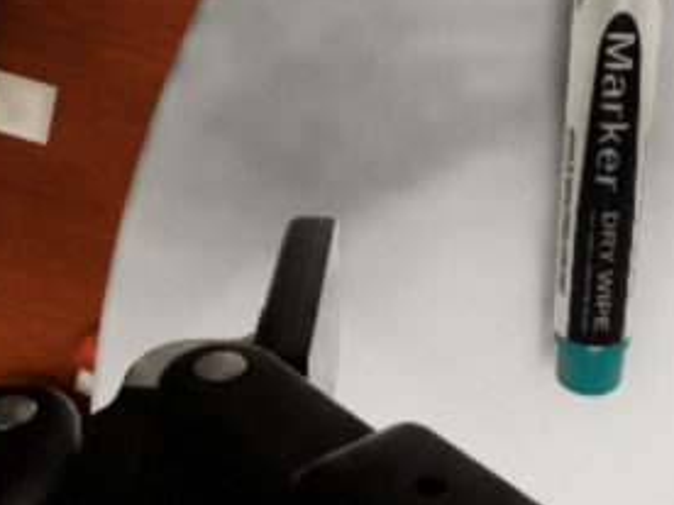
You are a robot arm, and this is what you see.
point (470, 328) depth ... 10.3 inches
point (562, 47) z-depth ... 9.2 inches
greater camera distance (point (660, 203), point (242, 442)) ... point (660, 203)
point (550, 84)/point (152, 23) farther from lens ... point (152, 23)
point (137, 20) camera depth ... 39.2 inches
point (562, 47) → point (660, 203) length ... 1.5 inches
